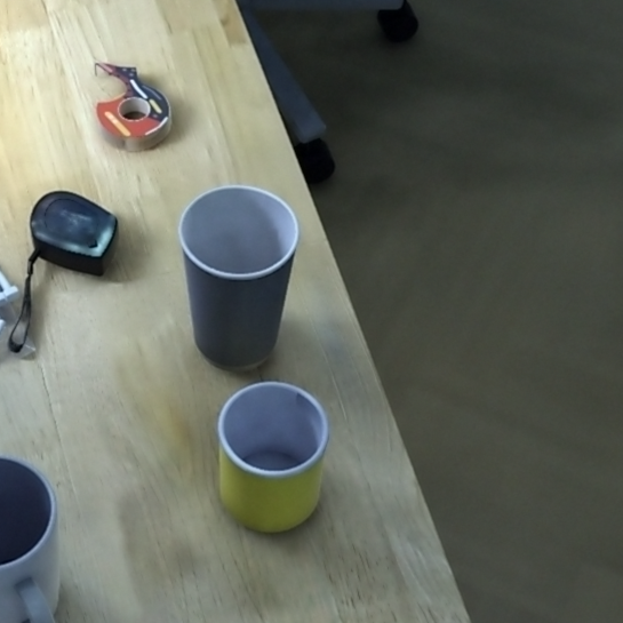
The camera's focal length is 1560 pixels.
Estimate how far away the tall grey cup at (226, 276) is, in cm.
114.0
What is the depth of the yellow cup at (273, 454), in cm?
113.1
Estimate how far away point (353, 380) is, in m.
1.185
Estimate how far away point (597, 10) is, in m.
2.404
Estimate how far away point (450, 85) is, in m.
2.330
